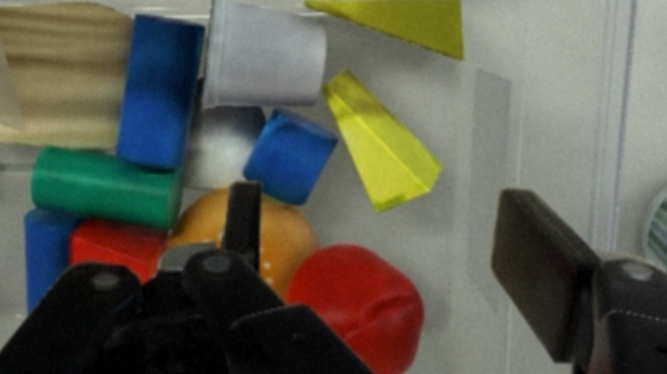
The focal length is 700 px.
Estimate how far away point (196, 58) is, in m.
0.286
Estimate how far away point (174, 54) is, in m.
0.279
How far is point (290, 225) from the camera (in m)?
0.300
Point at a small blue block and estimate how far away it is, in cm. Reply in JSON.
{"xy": [292, 158], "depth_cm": 28.2}
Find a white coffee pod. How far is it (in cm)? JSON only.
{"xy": [288, 75], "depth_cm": 26.5}
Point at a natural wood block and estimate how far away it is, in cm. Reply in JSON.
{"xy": [54, 48], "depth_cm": 30.2}
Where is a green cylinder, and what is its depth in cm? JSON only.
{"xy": [153, 206], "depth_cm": 29.1}
